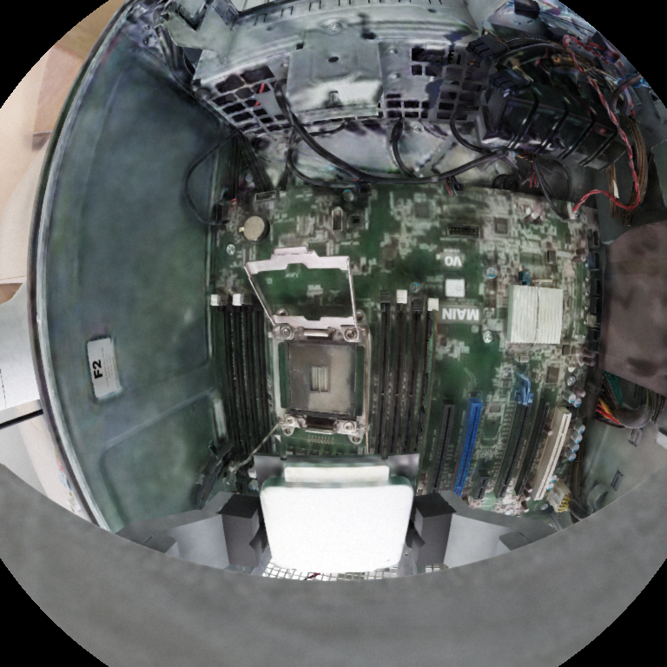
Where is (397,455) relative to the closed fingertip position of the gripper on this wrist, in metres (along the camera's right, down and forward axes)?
(0.016, -0.026, -0.008)

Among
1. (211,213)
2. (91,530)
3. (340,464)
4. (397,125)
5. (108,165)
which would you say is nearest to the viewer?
(91,530)

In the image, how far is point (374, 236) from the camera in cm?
18.1

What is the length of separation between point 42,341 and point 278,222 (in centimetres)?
17.1

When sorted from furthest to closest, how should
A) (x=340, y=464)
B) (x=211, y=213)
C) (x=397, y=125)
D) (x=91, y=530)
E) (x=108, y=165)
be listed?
(x=211, y=213), (x=397, y=125), (x=108, y=165), (x=340, y=464), (x=91, y=530)

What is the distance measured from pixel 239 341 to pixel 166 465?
11.2cm

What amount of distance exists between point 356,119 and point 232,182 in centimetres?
11.6

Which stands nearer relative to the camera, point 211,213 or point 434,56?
point 434,56

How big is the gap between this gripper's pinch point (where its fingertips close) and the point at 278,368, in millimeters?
143

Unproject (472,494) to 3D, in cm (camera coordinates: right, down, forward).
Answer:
(11.7, 13.5, 18.4)

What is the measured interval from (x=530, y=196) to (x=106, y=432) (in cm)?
31.3

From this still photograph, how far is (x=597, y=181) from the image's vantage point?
0.131m

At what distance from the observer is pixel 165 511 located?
145mm

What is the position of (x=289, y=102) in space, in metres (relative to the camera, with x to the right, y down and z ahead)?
(-0.022, -0.114, 0.102)

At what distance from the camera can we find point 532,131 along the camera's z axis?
0.109m

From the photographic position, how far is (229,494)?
0.229ft

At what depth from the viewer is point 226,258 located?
0.207 m

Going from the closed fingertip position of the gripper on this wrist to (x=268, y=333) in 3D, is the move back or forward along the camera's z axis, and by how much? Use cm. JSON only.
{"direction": "forward", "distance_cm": 12.6}

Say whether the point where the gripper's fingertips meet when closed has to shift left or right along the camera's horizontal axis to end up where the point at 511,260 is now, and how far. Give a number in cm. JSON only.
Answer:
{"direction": "right", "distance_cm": 12.4}

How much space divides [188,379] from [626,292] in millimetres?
307

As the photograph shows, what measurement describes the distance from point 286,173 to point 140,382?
18.7 centimetres

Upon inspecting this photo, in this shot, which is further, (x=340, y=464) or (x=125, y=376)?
(x=125, y=376)

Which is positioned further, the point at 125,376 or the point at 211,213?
the point at 211,213

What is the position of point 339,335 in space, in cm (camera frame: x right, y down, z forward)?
(0.4, 0.2, 19.4)

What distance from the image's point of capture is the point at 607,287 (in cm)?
12.1

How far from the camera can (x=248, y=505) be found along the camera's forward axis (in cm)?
6.4

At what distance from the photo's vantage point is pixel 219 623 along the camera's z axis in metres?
0.016
